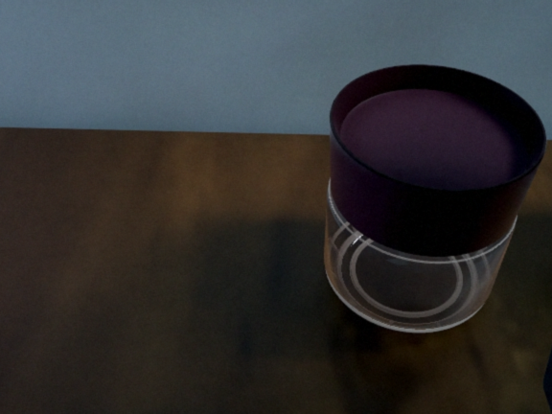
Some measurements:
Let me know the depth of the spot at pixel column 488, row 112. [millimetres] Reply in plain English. The spot at pixel column 488, row 112 has a depth from the camera of 301 millimeters.
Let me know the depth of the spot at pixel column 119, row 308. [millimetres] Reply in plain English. The spot at pixel column 119, row 308 has a depth from the camera of 330 millimeters.
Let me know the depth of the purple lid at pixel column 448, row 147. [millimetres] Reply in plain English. The purple lid at pixel column 448, row 147 has a depth from the camera of 281 millimeters.
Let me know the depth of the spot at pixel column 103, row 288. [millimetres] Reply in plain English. The spot at pixel column 103, row 288 has a depth from the camera of 339 millimeters.
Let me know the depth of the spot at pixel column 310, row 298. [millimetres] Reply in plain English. The spot at pixel column 310, row 298 has a depth from the camera of 333 millimeters.
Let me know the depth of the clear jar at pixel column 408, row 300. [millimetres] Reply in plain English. The clear jar at pixel column 408, row 300 has a depth from the camera of 290 millimeters.
